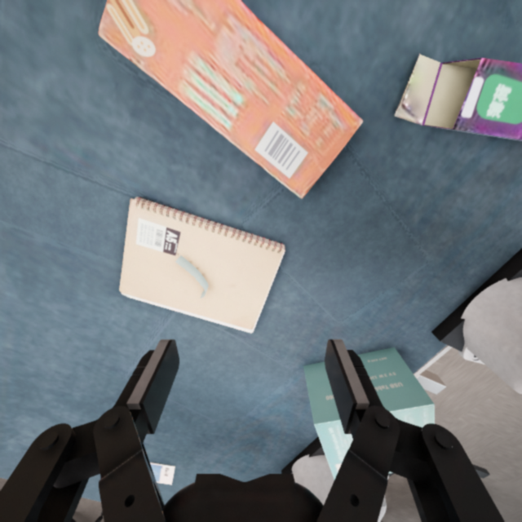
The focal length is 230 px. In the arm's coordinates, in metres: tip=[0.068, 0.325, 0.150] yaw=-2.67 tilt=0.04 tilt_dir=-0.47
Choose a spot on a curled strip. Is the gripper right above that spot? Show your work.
Curled strip: pixel (192, 267)
Spot straight below the gripper: (260, 236)
Offset right in the image: about -0.095 m
Offset up in the image: about -0.040 m
Image right, in the arm's axes = (cos(yaw), sin(yaw)) = (cos(-2.67), sin(-2.67)) = (-0.891, -0.454)
Image up, in the arm's axes = (-sin(yaw), cos(yaw)) = (0.454, -0.891)
Move = offset right * image right + offset up * image up = -0.095 * (-0.891, -0.454) + (-0.040) * (0.454, -0.891) = (0.066, 0.079) m
New position = tip + move = (0.068, 0.325) + (0.066, 0.079) = (0.134, 0.404) m
Distance to move = sqrt(0.066^2 + 0.079^2) = 0.103 m
Lined up (within 0.02 m)? 0.103 >= 0.02, so no
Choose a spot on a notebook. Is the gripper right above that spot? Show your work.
Notebook: pixel (151, 278)
Spot straight below the gripper: (260, 236)
Offset right in the image: about -0.159 m
Offset up in the image: about -0.061 m
Image right, in the arm's axes = (cos(yaw), sin(yaw)) = (cos(-2.67), sin(-2.67)) = (-0.891, -0.454)
Image up, in the arm's axes = (-sin(yaw), cos(yaw)) = (0.454, -0.891)
Move = offset right * image right + offset up * image up = -0.159 * (-0.891, -0.454) + (-0.061) * (0.454, -0.891) = (0.114, 0.127) m
New position = tip + move = (0.068, 0.325) + (0.114, 0.127) = (0.182, 0.452) m
Distance to move = sqrt(0.114^2 + 0.127^2) = 0.171 m
Lined up (within 0.02 m)? 0.171 >= 0.02, so no
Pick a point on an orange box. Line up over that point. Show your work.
Orange box: pixel (228, 64)
Spot straight below the gripper: (260, 236)
Offset right in the image: about -0.027 m
Offset up in the image: about 0.173 m
Image right, in the arm's axes = (cos(yaw), sin(yaw)) = (cos(-2.67), sin(-2.67)) = (-0.891, -0.454)
Image up, in the arm's axes = (-sin(yaw), cos(yaw)) = (0.454, -0.891)
Move = offset right * image right + offset up * image up = -0.027 * (-0.891, -0.454) + 0.173 * (0.454, -0.891) = (0.103, -0.142) m
New position = tip + move = (0.068, 0.325) + (0.103, -0.142) = (0.171, 0.183) m
Distance to move = sqrt(0.103^2 + (-0.142)^2) = 0.175 m
Lined up to begin with (within 0.02 m)? 0.175 >= 0.02, so no
